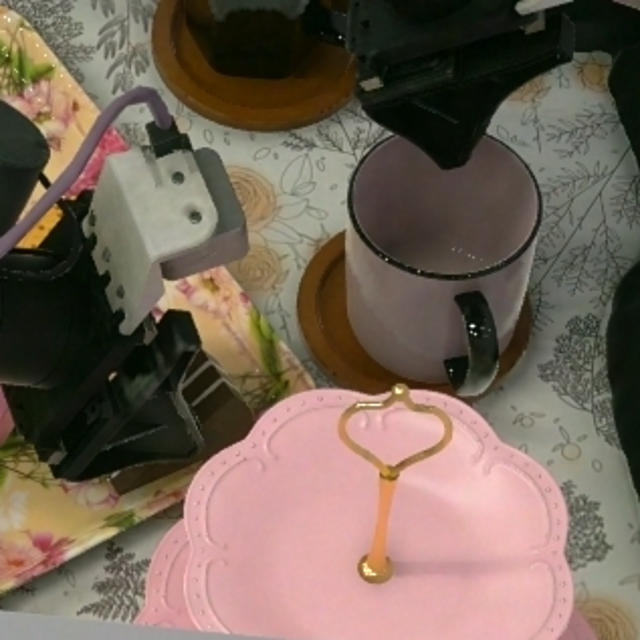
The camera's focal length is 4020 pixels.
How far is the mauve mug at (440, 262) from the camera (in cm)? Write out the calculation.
Actual span ≈ 8.5 cm
Edge pixels: (345, 258), (530, 267)
Span in the image = √((530 − 345)² + (267 − 258)²) = 185 px
Distance from the camera = focal length × actual span / span in the image = 4020 × 8.5 / 185 = 184.7 cm
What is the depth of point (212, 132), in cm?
196.3
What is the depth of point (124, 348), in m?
1.724
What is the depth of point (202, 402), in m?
1.832
